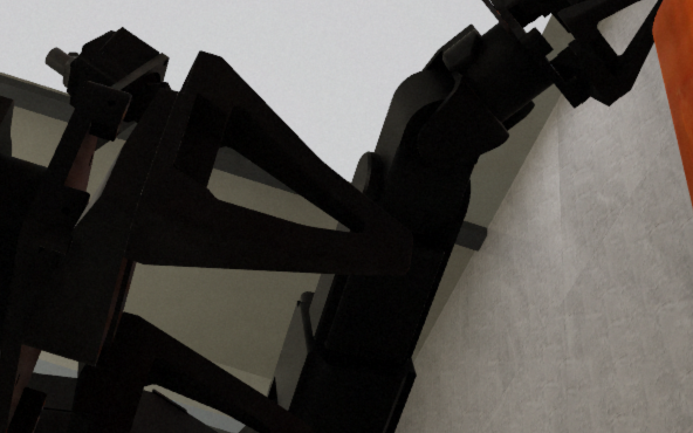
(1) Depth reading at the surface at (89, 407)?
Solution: 395 millimeters
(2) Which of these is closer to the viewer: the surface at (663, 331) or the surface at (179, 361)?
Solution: the surface at (179, 361)
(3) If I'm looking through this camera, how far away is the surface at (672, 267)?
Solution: 1845 millimeters
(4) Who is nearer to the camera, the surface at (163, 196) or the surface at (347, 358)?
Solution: the surface at (163, 196)
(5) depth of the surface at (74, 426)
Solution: 398 millimeters
